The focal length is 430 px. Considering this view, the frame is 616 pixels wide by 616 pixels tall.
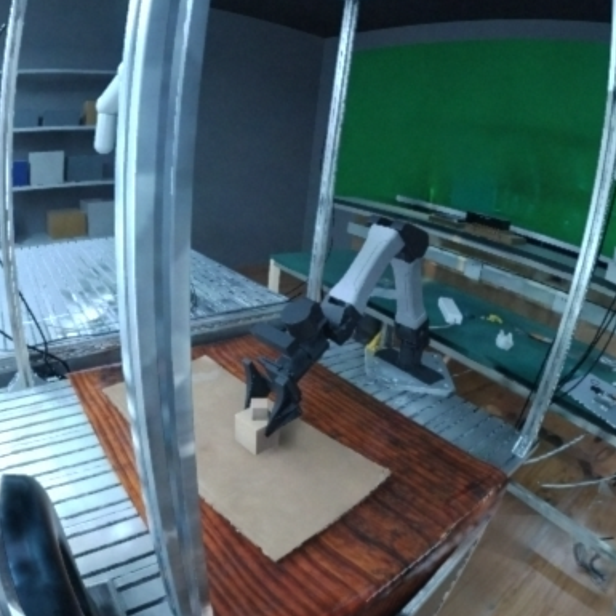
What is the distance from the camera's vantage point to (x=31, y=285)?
1.27 m

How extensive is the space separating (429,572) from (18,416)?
859mm

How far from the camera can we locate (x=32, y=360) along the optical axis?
866mm

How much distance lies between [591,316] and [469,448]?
3.376 ft

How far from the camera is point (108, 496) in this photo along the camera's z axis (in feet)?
1.98

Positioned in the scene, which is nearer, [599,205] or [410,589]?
[410,589]

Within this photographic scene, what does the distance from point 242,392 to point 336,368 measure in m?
0.29

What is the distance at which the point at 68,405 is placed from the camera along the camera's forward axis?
82.1cm

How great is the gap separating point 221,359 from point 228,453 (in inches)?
15.42

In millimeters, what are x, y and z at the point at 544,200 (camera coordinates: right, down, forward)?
(1006, -466, 1615)

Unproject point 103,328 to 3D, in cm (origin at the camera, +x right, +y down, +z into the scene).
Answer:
(-52.9, 5.0, 103.0)

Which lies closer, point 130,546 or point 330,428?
point 130,546

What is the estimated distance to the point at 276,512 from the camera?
619 millimetres

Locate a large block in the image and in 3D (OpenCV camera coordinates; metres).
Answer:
(256,436), at (-0.091, 0.225, 0.734)

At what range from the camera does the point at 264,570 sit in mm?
520

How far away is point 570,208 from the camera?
1.53m

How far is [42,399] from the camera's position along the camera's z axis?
82.0cm
